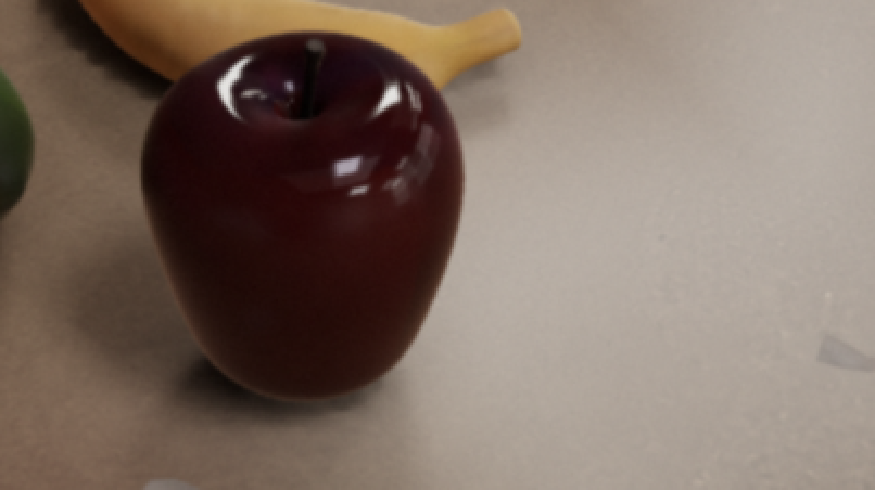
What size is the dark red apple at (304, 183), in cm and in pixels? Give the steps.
Actual size: about 8.5 cm
Edge pixels: (256, 39), (371, 383)
Size in pixels = sqrt((371 - 256)^2 + (383 - 39)^2) = 363 px
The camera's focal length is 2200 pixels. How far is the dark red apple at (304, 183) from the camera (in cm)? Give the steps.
Depth = focal length * actual size / size in pixels = 2200 * 8.5 / 363 = 51.5 cm
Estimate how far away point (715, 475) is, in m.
0.504
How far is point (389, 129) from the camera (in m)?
0.487
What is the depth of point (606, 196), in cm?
59.7
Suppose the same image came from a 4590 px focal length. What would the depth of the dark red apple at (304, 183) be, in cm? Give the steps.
Depth = focal length * actual size / size in pixels = 4590 * 8.5 / 363 = 107.5 cm
